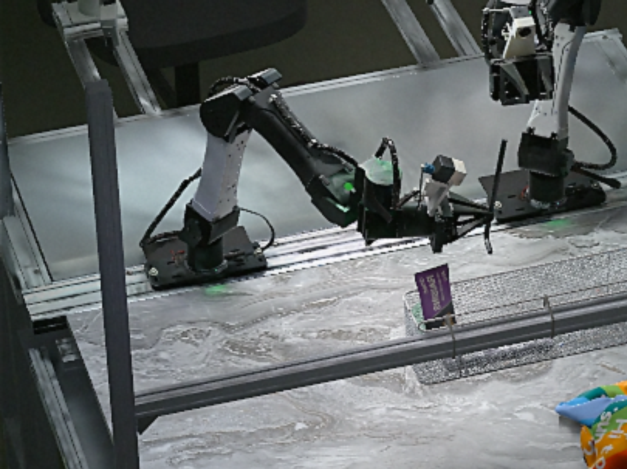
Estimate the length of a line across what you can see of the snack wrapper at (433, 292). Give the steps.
Real span ≈ 4.6 cm
Edges: (419, 295), (450, 289)
Span in pixels = sqrt((450 - 419)^2 + (295 - 289)^2) = 32 px
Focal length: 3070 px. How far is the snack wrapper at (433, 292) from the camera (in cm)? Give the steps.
Distance = focal length * real span / span in pixels = 3070 * 4.6 / 32 = 441.3 cm
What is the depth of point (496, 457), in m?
4.771
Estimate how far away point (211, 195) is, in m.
4.996
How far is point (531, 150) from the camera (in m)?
5.185
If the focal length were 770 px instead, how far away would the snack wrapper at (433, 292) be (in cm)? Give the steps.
Distance = focal length * real span / span in pixels = 770 * 4.6 / 32 = 110.7 cm
